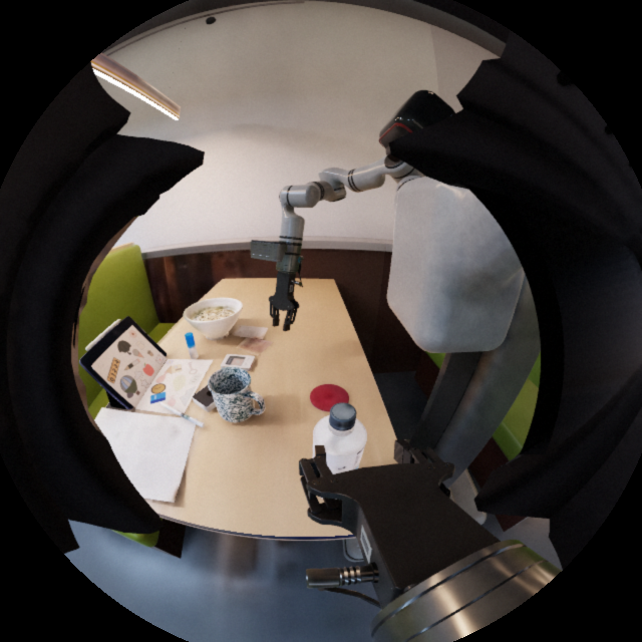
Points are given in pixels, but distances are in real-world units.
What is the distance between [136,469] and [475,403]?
684mm

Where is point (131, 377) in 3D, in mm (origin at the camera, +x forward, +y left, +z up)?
(471, 489, -146)

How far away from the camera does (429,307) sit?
0.970 ft

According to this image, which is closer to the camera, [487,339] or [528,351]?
[487,339]

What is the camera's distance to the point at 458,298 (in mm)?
273

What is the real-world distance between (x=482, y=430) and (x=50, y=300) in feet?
2.161

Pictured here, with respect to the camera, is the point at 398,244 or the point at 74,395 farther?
the point at 398,244

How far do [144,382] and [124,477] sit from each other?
0.689 metres

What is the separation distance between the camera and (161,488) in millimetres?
275

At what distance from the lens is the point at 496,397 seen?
39.6cm

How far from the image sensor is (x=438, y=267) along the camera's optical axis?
0.883ft

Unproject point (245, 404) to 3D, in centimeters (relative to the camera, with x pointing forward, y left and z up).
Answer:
(43.9, 15.0, -16.6)

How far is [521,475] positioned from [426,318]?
32.1 cm

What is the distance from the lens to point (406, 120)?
213 mm

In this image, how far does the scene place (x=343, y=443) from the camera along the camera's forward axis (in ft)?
0.811

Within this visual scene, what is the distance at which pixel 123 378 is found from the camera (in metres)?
0.446

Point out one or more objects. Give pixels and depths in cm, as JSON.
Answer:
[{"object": "flat illustrated sheet", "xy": [175, 372], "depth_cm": 57.2}, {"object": "leaning illustrated sheet", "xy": [125, 371], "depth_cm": 46.3}, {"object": "black tablet", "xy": [97, 347], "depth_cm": 41.4}]

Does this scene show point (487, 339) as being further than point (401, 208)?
No
